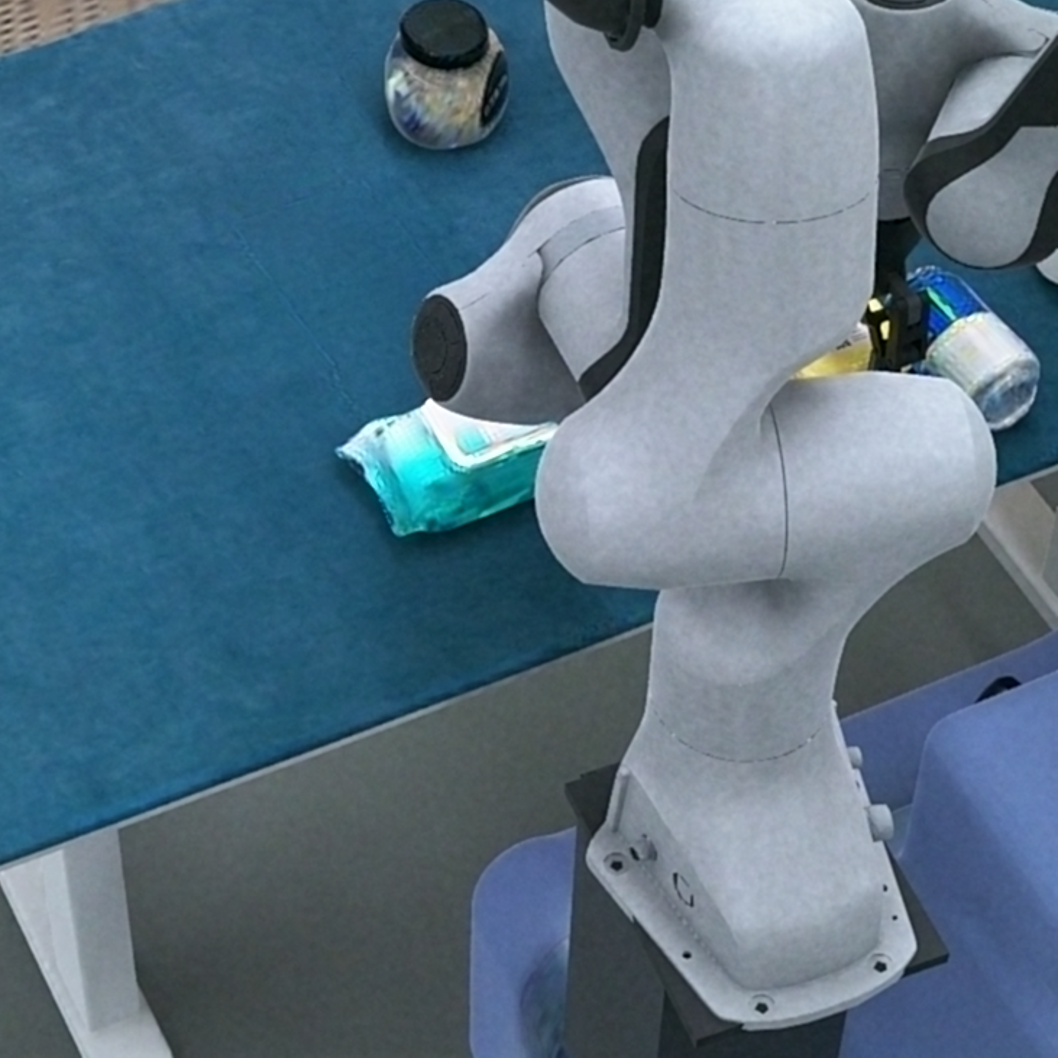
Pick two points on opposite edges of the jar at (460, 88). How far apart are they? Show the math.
Real size ≈ 9.4 cm
Opposite edges: (385, 91), (509, 87)
Size in pixels = √((509 - 385)² + (91 - 87)²) = 124 px
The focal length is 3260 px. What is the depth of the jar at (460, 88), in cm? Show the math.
Distance = focal length × real size / size in pixels = 3260 × 9.4 / 124 = 247.1 cm
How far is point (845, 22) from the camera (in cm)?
165.2
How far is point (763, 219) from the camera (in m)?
1.675
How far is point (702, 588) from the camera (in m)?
1.901
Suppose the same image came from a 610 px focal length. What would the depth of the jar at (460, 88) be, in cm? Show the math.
Distance = focal length × real size / size in pixels = 610 × 9.4 / 124 = 46.2 cm
